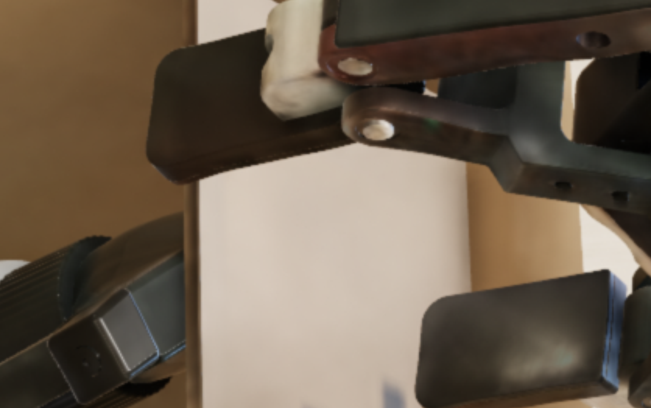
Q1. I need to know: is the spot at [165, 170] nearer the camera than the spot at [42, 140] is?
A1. Yes.

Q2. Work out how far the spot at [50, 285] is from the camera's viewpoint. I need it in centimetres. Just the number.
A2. 85

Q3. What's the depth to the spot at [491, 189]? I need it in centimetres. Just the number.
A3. 89

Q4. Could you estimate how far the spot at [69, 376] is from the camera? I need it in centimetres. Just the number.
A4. 80

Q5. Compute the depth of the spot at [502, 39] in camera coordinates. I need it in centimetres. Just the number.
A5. 69

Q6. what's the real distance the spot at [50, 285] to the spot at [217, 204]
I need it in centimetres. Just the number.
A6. 4

